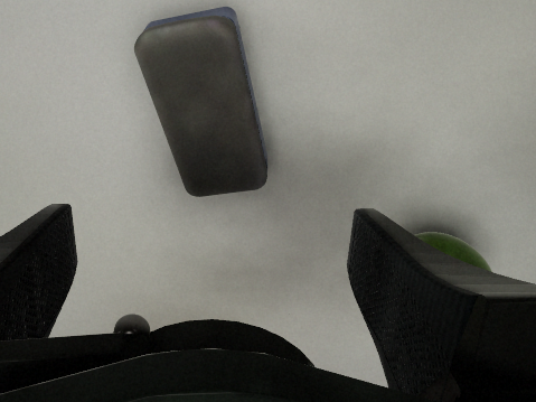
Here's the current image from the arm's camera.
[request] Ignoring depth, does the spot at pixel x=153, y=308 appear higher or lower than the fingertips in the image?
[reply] In the image, the spot at pixel x=153, y=308 appears lower than the fingertips.
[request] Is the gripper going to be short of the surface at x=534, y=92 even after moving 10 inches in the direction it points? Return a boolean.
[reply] False
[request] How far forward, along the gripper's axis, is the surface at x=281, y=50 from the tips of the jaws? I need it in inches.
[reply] That'd be 6.2 inches.
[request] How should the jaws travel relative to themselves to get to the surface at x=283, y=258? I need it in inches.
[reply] Estimate: 2.1 inches right, 5.3 inches down and 7.9 inches forward.
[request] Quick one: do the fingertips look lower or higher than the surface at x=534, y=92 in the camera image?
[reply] In the camera image, the fingertips appear lower than the surface at x=534, y=92.
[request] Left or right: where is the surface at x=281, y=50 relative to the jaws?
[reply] Right, as far as I can tell.
